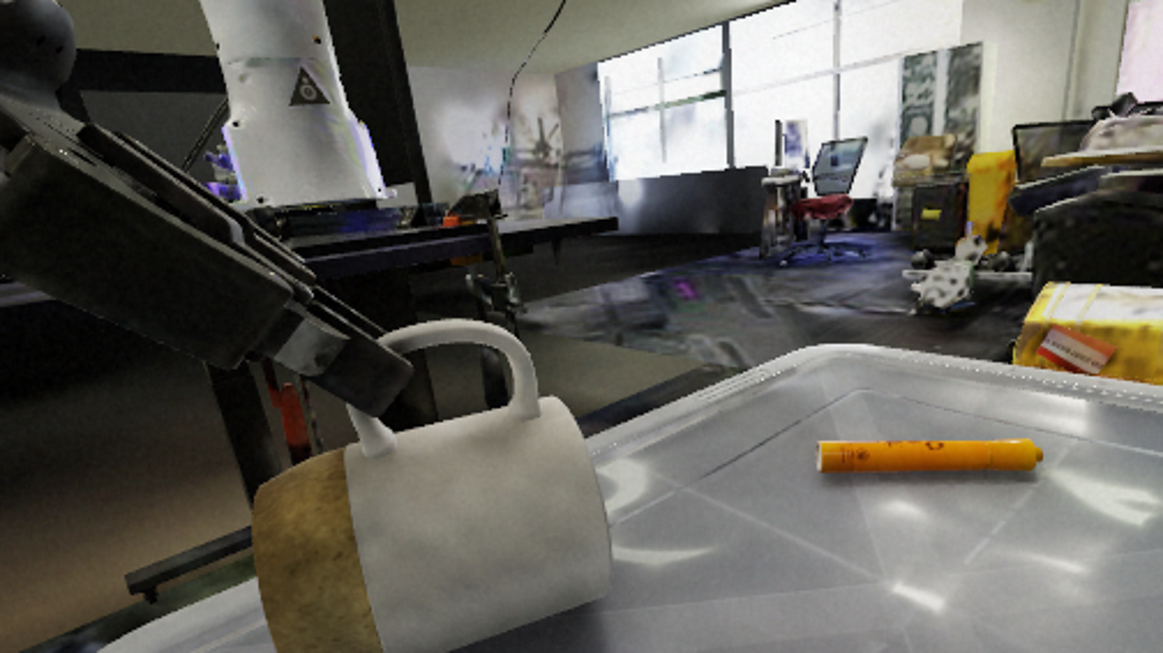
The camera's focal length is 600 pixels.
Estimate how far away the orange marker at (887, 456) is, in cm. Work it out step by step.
Actual size ≈ 9.2 cm
Edge pixels: (817, 456), (987, 456)
Apparent size = 987 − 817 = 170 px
Distance = focal length × actual size ÷ apparent size = 600 × 9.2 ÷ 170 = 32.5 cm
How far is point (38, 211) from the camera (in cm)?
12.2
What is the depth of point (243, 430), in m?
1.41
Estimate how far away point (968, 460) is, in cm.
33.8
